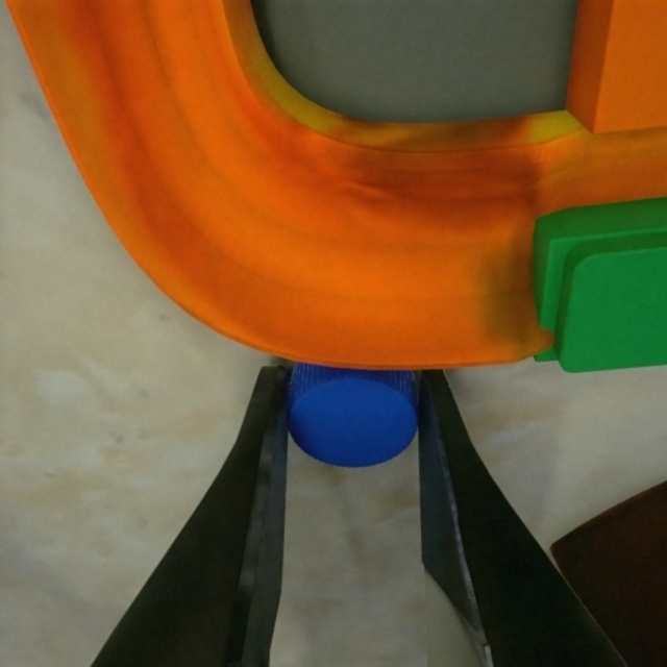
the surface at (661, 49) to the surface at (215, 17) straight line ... 2 inches
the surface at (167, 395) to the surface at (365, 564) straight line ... 4 inches
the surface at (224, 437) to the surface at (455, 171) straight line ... 4 inches
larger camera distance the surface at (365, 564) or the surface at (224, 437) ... The surface at (365, 564)
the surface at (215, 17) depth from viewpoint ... 3 inches
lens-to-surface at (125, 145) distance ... 3 inches
